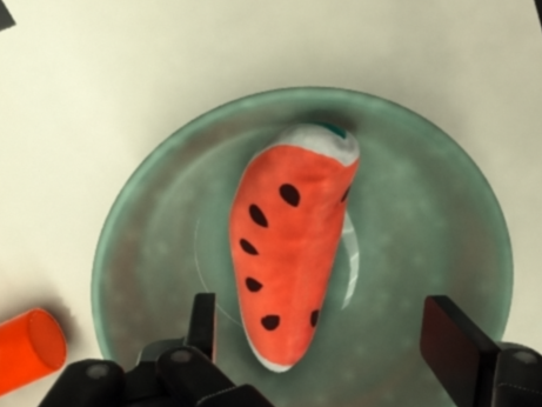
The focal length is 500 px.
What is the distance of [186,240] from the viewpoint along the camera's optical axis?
25.5 cm

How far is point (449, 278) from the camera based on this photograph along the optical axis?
0.752 ft

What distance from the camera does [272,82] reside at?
262 millimetres

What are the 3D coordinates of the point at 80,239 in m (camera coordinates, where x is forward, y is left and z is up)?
(0.272, 0.107, -0.020)

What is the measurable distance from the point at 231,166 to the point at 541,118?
0.17 meters

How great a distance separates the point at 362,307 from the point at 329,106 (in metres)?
0.13

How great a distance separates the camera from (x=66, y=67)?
0.25 metres

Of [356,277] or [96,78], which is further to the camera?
[356,277]

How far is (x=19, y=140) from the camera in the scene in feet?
0.84

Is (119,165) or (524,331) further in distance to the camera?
(524,331)

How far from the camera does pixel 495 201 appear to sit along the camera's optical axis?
194 mm

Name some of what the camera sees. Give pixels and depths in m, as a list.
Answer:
- watermelon slice toy (282, 241): 0.216 m
- orange red squeeze bottle (14, 352): 0.249 m

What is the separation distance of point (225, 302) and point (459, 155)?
0.14 metres

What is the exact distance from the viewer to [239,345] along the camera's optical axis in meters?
0.27

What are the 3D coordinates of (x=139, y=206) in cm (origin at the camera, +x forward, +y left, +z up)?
(19.5, 5.3, -0.1)

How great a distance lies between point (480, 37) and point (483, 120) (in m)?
0.04

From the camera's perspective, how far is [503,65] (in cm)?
27.2

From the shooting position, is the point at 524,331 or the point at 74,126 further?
the point at 524,331
